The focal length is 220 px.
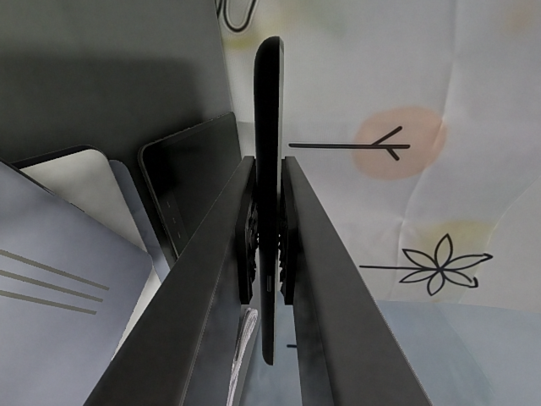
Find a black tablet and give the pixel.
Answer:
(265, 85)

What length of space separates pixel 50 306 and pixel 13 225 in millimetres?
38

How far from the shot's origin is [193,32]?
23.0cm

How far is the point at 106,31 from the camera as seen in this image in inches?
5.41

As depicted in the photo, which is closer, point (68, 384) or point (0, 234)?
point (0, 234)

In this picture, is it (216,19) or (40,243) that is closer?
(40,243)

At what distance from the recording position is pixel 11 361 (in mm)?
83

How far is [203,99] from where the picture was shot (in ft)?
0.83

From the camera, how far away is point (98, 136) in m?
0.13

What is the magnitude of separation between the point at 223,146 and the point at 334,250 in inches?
11.03

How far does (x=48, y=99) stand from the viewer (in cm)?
10.9

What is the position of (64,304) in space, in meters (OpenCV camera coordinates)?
(-0.094, 0.046, 0.100)

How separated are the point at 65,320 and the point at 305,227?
5.00 inches

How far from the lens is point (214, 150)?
0.877 ft

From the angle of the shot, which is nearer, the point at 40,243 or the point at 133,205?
the point at 40,243

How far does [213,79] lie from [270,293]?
11.01 inches

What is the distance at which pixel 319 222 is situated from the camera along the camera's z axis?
0.140 feet

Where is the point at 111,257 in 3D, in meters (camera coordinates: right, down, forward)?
(-0.089, 0.030, 0.122)
